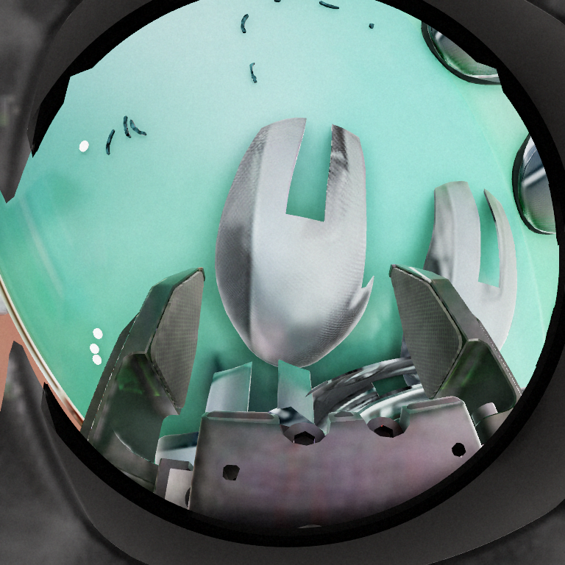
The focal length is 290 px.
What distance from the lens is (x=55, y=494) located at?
1.1 centimetres

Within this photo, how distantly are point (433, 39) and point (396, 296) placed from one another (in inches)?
5.53

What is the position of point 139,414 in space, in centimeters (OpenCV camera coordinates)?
(-3.5, 3.2, 6.0)

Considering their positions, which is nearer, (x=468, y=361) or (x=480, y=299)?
(x=468, y=361)

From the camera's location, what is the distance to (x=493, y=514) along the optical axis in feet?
0.036

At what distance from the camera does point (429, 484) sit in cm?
2.3

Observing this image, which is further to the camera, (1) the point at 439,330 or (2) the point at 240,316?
(2) the point at 240,316

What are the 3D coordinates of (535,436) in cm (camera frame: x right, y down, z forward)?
(1.4, 0.9, 1.0)

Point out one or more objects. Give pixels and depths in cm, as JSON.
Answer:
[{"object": "grey mouse shell", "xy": [276, 254], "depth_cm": 10.3}]

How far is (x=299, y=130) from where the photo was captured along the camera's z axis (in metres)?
0.112

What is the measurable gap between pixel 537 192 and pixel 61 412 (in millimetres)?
188

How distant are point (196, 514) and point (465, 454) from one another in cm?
3.0

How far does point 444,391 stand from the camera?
0.235 feet

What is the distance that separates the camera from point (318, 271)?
10.3cm

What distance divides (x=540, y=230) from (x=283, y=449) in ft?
0.604

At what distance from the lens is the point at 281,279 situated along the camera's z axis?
105 millimetres

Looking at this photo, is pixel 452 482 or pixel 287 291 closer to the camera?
pixel 452 482

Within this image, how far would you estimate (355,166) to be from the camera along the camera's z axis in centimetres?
11.0
